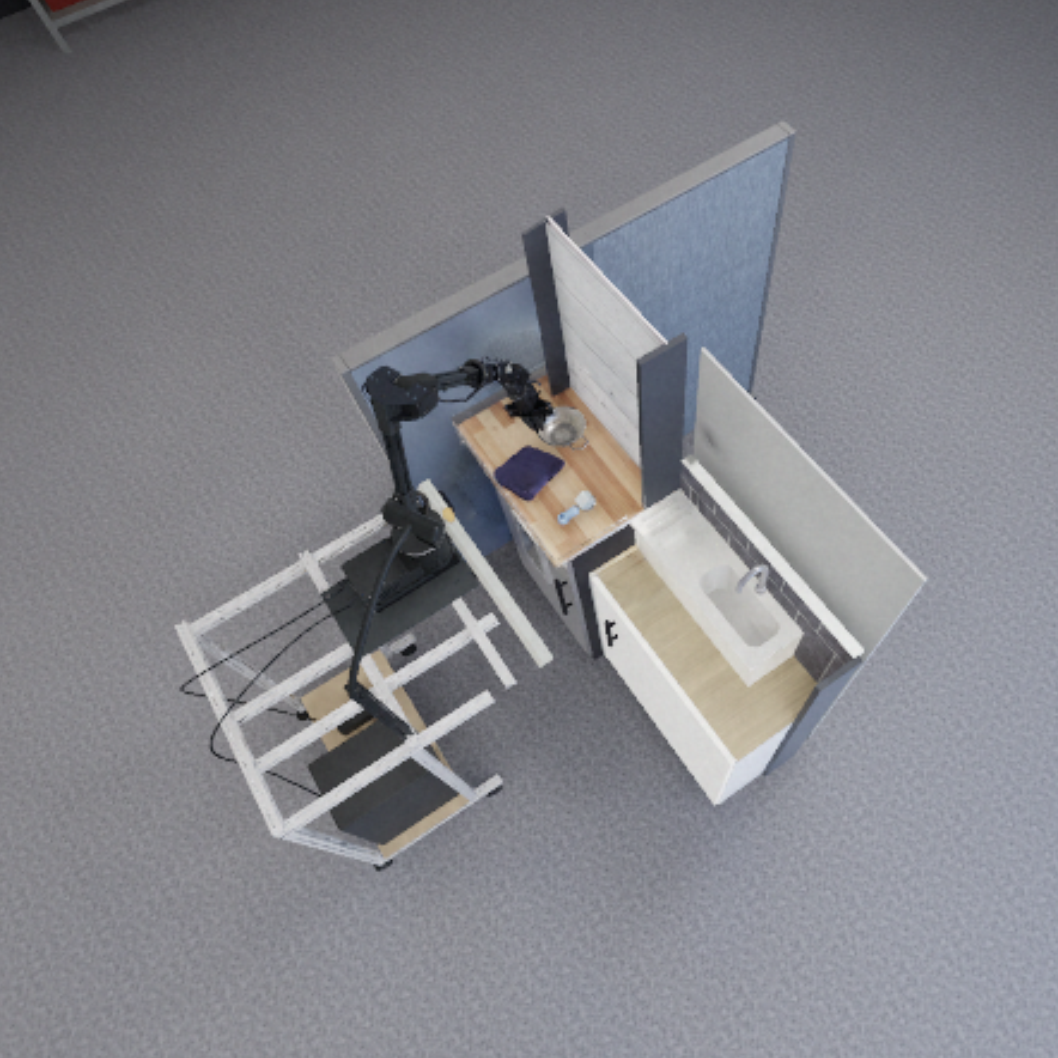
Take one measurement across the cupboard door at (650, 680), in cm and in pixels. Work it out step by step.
Real span ≈ 46.5 cm
Endpoints: (596, 605), (725, 783)
Span in the image = √((725 − 596)² + (783 − 605)²) = 220 px
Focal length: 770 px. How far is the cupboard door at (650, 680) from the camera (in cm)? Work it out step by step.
Distance from the camera = focal length × real span ÷ span in the image = 770 × 46.5 ÷ 220 = 162.8 cm
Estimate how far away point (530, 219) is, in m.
2.680
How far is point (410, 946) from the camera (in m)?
1.747
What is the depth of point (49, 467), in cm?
234.8
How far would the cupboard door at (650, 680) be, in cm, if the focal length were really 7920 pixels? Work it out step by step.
Distance from the camera = focal length × real span ÷ span in the image = 7920 × 46.5 ÷ 220 = 1674.0 cm
